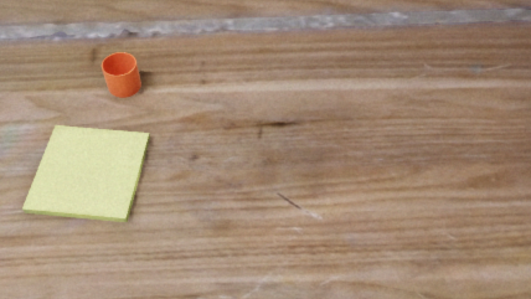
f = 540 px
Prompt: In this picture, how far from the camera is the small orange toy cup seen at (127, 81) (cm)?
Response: 43.1 cm

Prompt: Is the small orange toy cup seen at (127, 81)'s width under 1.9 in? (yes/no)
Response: yes

